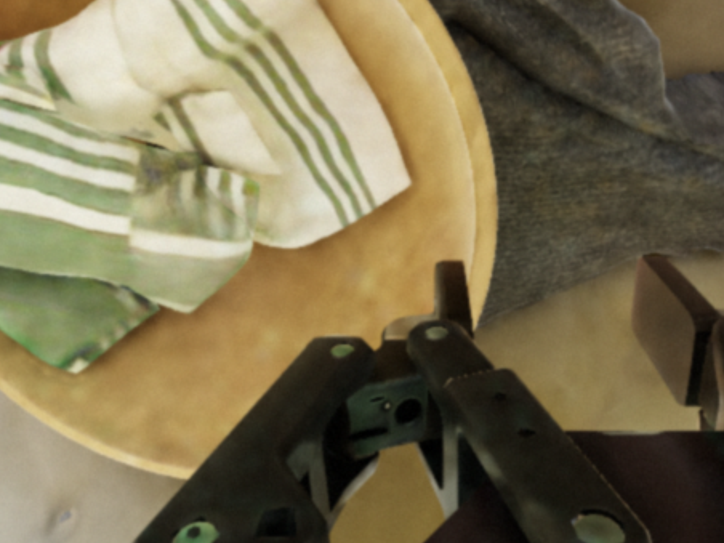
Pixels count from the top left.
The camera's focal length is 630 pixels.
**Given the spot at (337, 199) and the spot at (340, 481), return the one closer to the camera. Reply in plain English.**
The spot at (340, 481) is closest.

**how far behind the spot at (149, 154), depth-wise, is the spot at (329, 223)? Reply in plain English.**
Approximately 8.1 cm.

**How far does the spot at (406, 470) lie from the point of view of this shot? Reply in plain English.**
It's roughly 41.0 cm from the lens.

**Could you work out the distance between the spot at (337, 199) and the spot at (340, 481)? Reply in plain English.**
They're about 24.7 cm apart.

